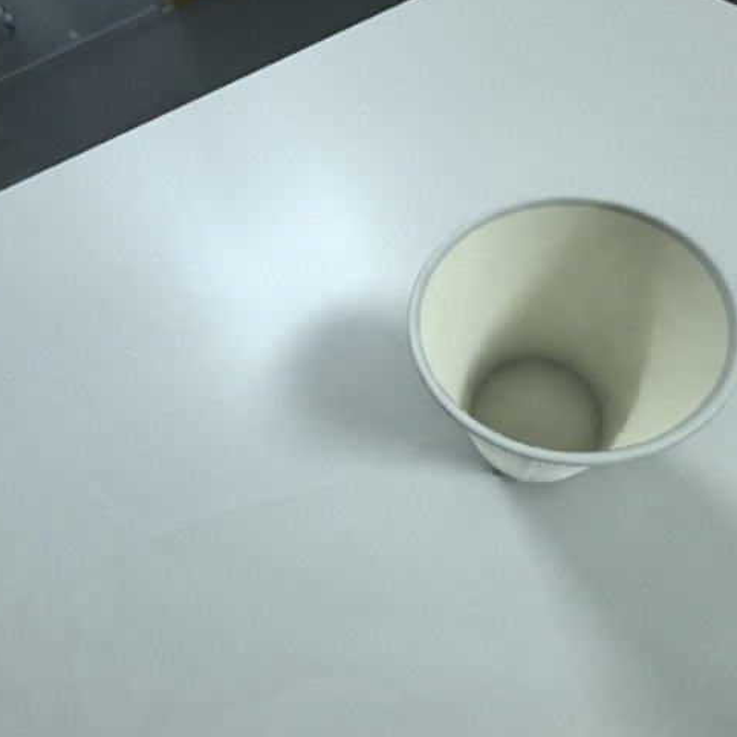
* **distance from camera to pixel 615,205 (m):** 0.109
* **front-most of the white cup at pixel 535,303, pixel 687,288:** pixel 687,288
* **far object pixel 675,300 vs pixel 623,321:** pixel 623,321
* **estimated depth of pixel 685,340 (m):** 0.106
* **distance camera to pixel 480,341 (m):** 0.165
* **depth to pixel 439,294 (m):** 0.127
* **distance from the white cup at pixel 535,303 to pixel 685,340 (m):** 0.055
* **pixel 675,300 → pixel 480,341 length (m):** 0.069
